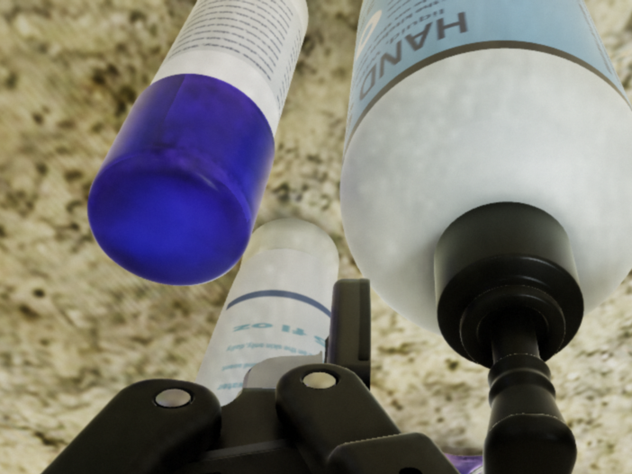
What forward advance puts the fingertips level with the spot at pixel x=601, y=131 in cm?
roughly 1.8 centimeters
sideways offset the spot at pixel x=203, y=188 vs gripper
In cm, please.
6.0 centimeters left
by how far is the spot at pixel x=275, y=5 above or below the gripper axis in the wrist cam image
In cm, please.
4.6 centimeters up
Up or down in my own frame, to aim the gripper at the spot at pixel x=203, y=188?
up
